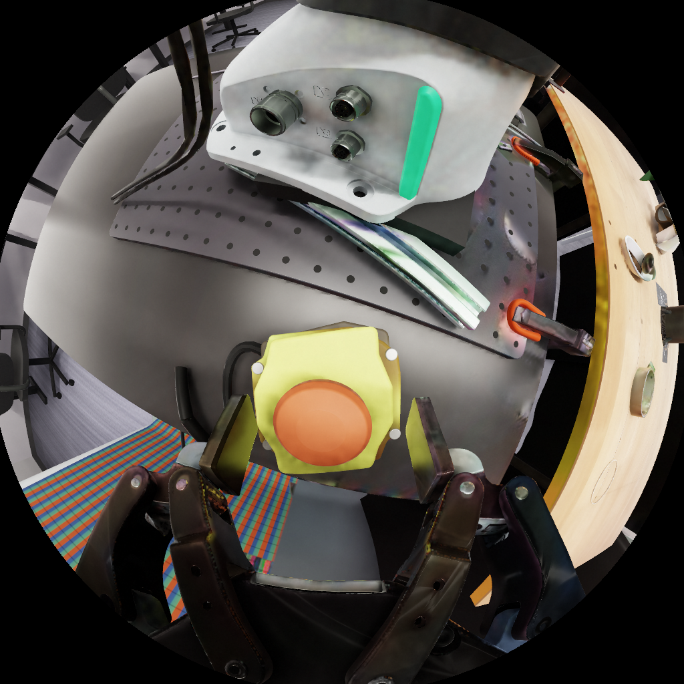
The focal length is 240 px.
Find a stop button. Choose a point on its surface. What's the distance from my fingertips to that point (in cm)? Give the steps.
Where the fingertips would meet: pixel (327, 404), depth: about 10.5 cm
Stop button: pixel (326, 425), depth: about 9.2 cm
Forward = object depth - fingertip depth = 9.2 - 10.5 = -1.3 cm
Right of the fingertips: about 0.0 cm
Down from the fingertips: about 0.5 cm
Straight-line distance = sqrt(forward^2 + right^2 + down^2) = sqrt((-1.3)^2 + 0.0^2 + 0.5^2) = 1.4 cm
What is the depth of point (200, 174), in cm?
17.0
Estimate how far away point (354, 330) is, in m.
0.123
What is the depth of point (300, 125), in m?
0.098
